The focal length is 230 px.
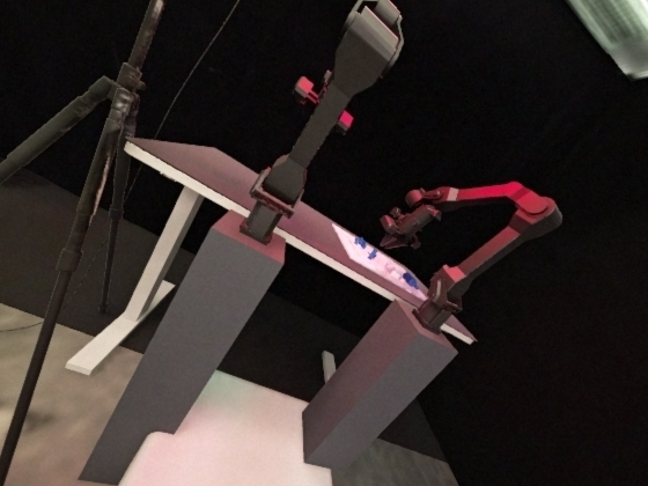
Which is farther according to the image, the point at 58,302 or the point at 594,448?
the point at 594,448

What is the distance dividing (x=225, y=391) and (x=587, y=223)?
1.923 meters

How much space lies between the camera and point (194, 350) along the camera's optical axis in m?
0.483

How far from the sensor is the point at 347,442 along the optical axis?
2.159ft

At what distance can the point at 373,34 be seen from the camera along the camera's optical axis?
0.301 meters

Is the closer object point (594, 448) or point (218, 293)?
point (218, 293)

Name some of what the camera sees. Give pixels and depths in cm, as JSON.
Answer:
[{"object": "white task board", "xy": [385, 266], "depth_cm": 92.4}, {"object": "light stand", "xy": [130, 79], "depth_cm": 47.6}]

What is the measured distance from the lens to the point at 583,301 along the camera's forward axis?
112.6 cm

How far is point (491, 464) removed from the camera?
113.5 cm

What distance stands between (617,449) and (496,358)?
49.7 cm

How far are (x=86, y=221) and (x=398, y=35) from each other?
65.6 cm

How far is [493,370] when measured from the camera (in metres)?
1.314

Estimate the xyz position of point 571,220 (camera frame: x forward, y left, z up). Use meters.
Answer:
(1.339, -1.450, 0.132)

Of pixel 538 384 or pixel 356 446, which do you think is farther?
pixel 538 384

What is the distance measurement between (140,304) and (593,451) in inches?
72.91

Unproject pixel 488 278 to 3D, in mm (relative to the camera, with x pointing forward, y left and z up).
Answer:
(1601, -1152, -245)

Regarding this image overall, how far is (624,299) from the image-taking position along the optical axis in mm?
1013

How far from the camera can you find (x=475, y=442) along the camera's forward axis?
1233 mm
